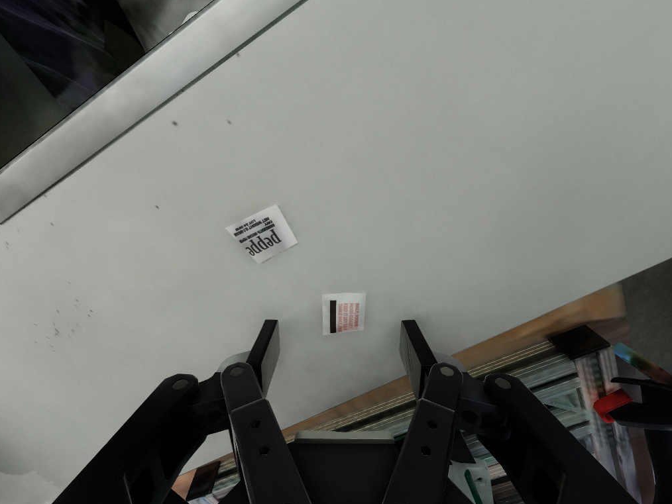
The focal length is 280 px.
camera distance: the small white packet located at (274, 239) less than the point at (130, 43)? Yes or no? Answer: yes
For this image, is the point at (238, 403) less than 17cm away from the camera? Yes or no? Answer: yes
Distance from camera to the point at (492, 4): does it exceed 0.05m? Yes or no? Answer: yes
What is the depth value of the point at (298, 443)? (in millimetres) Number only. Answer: 83
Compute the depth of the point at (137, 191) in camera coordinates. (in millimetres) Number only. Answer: 140
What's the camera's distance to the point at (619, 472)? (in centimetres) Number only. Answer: 34.1
